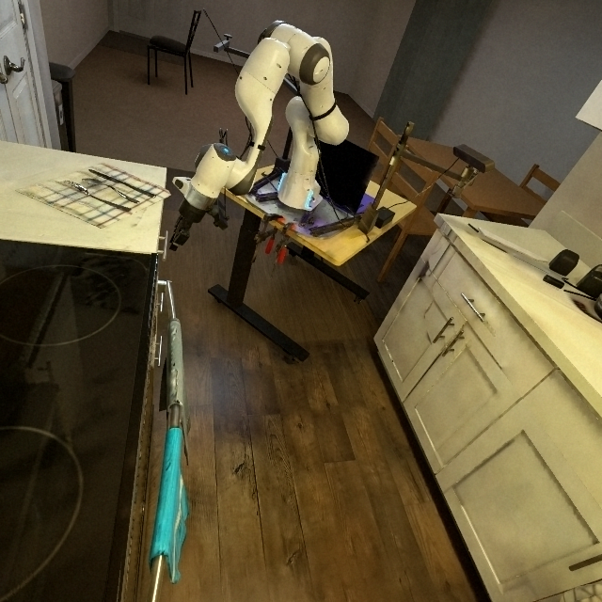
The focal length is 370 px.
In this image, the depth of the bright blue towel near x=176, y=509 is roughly 2.2 feet.
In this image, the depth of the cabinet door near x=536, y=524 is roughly 3.7 feet.
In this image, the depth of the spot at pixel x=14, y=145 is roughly 3.6 feet.
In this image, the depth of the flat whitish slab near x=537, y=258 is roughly 4.9 feet.
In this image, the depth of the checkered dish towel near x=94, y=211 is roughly 3.2 feet.
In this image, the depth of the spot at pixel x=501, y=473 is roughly 4.2 feet.
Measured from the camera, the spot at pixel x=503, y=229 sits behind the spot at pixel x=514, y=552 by 1.6 feet.
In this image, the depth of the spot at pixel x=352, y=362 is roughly 6.9 feet.
